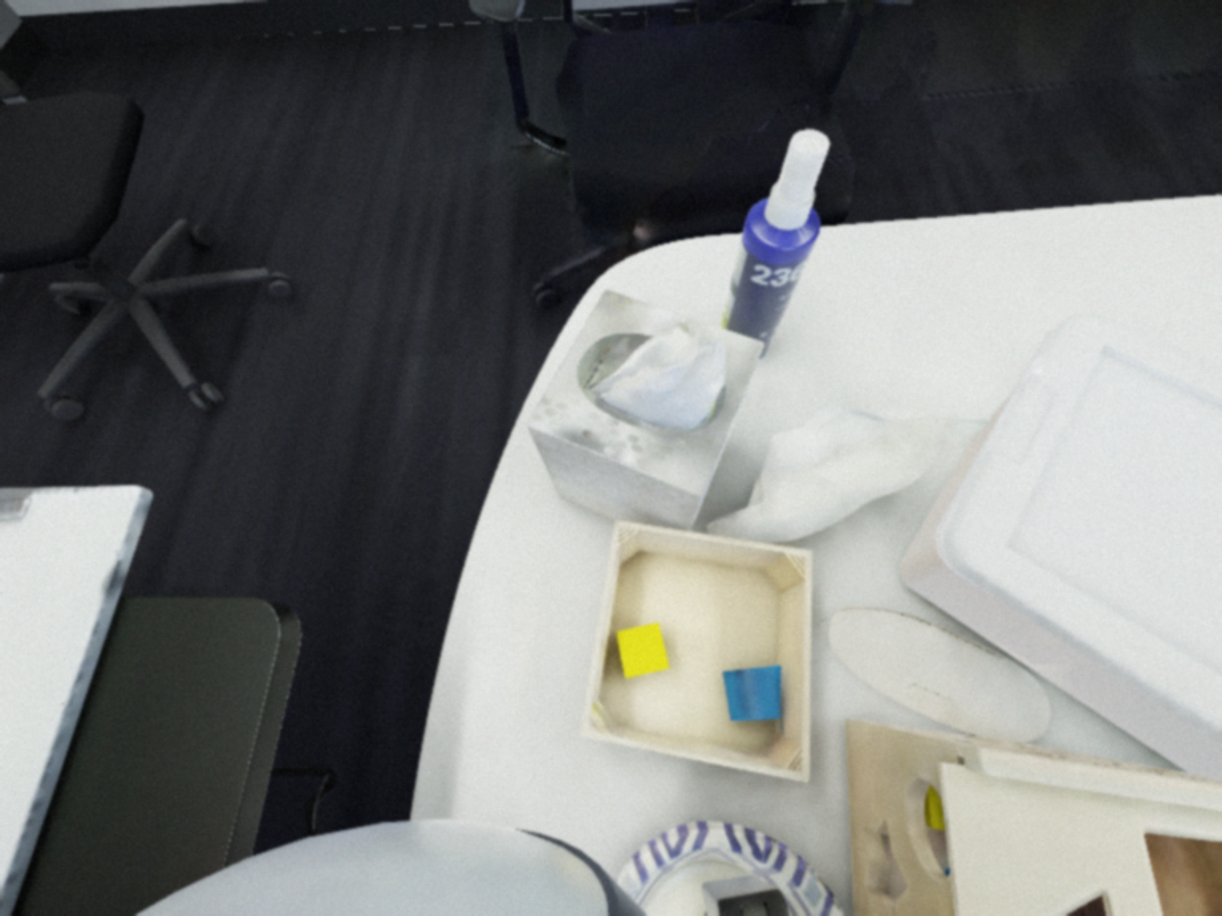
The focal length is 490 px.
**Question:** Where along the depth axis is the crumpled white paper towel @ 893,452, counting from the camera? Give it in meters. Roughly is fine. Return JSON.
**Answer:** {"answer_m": 0.33}

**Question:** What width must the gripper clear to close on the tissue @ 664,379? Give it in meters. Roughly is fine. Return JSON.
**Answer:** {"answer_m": 0.05}

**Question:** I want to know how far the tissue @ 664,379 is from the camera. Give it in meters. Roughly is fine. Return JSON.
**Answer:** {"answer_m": 0.22}

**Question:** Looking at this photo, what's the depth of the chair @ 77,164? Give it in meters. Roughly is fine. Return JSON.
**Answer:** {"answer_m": 1.00}

